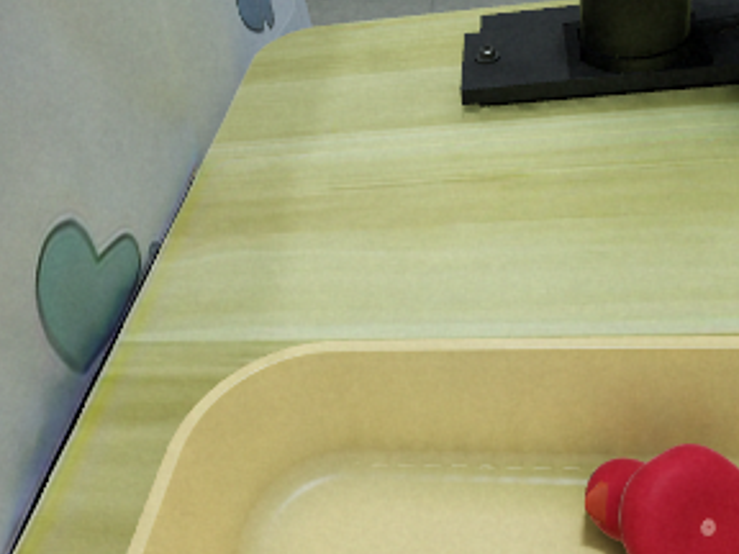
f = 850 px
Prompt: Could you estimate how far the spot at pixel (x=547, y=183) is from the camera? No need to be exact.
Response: 46 cm

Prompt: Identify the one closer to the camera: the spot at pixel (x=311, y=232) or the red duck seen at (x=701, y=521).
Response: the red duck seen at (x=701, y=521)

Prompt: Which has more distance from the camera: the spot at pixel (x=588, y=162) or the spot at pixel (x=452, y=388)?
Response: the spot at pixel (x=588, y=162)

